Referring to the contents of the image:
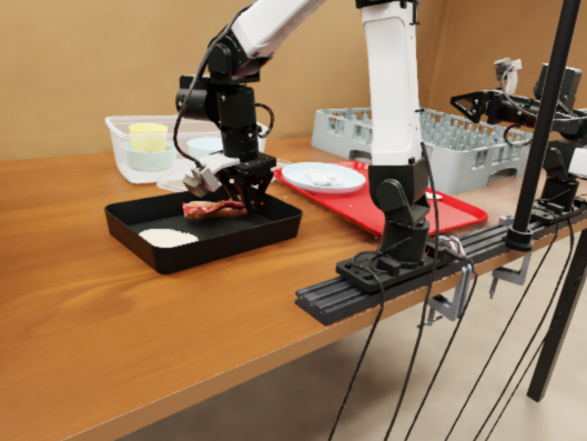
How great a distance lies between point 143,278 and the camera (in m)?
0.663

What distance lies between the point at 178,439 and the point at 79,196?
0.800 metres

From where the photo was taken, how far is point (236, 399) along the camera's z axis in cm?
153.5

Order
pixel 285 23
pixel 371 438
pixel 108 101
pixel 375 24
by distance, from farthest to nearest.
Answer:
pixel 371 438, pixel 108 101, pixel 285 23, pixel 375 24

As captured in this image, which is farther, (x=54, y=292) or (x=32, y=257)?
(x=32, y=257)

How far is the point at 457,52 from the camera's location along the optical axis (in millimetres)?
1715

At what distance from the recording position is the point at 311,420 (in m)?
1.477

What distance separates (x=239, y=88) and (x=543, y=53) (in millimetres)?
1172

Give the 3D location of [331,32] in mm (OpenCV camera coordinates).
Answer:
(114, -561, 1473)

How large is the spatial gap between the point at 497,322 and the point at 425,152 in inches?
66.12

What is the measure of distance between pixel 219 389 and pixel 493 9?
1564 mm

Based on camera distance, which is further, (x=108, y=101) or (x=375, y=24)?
(x=108, y=101)

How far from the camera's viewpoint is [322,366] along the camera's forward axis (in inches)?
67.50

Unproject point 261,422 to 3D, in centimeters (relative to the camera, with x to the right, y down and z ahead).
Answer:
(-9.3, 59.3, 145.5)

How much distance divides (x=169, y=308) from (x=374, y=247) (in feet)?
1.197

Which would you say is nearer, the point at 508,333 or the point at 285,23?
the point at 285,23

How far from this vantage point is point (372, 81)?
24.55 inches

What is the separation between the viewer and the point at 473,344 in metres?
1.905

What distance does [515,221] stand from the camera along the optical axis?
0.831m

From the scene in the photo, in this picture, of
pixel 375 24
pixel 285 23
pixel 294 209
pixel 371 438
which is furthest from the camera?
pixel 371 438

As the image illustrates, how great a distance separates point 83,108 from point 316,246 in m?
0.656

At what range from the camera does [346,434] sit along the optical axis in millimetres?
1435

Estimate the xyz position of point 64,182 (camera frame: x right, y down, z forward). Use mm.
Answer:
(-436, -72, 969)
